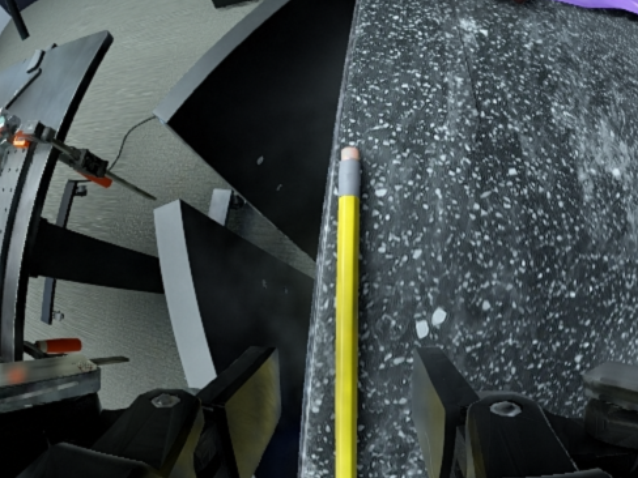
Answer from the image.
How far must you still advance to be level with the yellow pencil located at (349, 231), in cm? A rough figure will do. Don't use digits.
Two centimetres
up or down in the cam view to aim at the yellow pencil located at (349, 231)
Up
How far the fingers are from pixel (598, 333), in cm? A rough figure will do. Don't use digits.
Ten centimetres
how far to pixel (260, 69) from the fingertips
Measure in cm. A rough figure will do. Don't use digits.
Twenty-three centimetres
